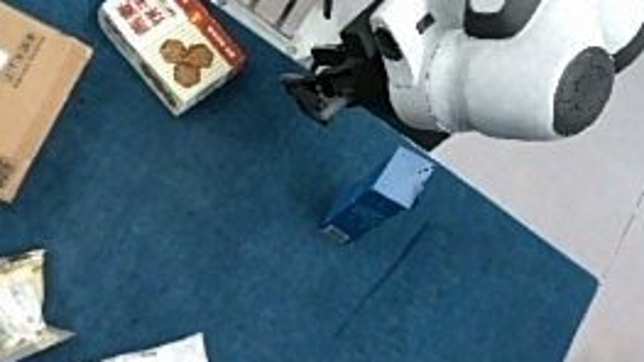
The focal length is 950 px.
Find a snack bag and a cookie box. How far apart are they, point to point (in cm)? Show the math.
Snack bag: at (11, 284), depth ≈ 102.8 cm
Cookie box: at (145, 35), depth ≈ 111.9 cm
Offset in the image plane ≈ 32.2 cm
Depth offset = 111.9 − 102.8 = 9.1 cm
Distance = √(offset in the image plane² + depth offset²) = √(32.2² + 9.1²) = 33.5 cm
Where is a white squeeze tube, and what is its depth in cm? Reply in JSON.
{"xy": [160, 360], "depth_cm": 108.4}
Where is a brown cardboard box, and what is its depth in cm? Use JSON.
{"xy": [11, 79], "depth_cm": 103.4}
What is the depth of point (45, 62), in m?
1.048
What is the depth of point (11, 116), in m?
1.027
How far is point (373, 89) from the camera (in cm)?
85.6
